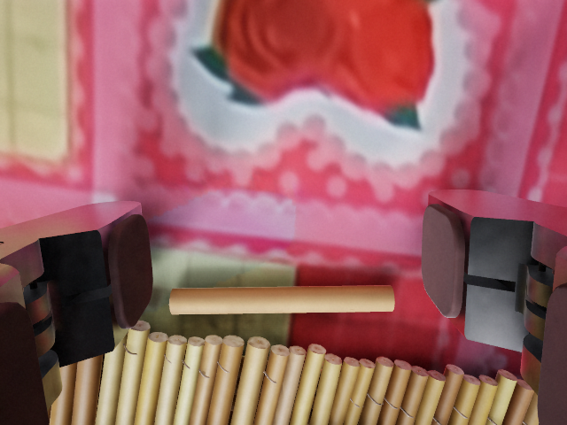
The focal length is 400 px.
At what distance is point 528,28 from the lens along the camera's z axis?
13.7 cm

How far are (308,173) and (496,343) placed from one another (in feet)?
0.261

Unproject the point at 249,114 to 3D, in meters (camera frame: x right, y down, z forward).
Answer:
(-0.012, -0.035, 0.142)

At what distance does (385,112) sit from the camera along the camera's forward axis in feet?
0.466

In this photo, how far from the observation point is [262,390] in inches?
5.92

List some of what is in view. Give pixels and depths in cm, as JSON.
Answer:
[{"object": "loose bamboo stick", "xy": [283, 300], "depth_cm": 14.6}]

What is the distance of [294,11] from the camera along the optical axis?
135 mm

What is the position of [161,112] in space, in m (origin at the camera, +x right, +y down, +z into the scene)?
(-0.043, -0.036, 0.142)

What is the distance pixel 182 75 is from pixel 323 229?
0.245 feet

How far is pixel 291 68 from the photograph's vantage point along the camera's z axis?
0.456 ft

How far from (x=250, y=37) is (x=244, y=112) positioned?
0.025 meters

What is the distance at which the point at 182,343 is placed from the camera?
0.145m

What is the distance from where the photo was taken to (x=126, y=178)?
146mm

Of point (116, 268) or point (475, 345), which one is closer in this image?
point (116, 268)

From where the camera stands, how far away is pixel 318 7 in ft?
0.444

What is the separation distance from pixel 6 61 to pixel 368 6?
126 mm

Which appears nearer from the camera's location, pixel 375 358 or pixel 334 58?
pixel 334 58

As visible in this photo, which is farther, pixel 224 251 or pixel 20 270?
pixel 224 251
